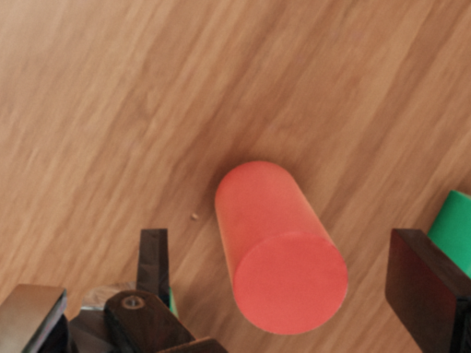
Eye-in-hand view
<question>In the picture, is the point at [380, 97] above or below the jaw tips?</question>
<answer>Above</answer>
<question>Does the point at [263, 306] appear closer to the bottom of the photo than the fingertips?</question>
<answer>Yes</answer>
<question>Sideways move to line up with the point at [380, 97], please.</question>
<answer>Right: 4.2 centimeters</answer>
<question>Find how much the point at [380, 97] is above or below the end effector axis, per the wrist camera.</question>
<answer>Up: 3.6 centimeters</answer>
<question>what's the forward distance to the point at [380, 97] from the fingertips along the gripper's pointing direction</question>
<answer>4.6 centimeters</answer>
